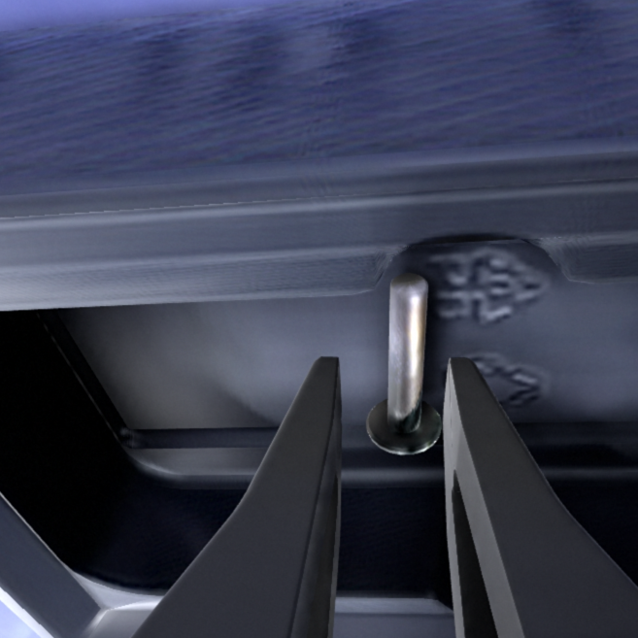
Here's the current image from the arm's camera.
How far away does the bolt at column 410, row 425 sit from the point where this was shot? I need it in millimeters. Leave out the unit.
128
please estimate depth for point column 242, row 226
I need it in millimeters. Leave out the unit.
77
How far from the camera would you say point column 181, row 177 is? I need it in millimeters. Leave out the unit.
72
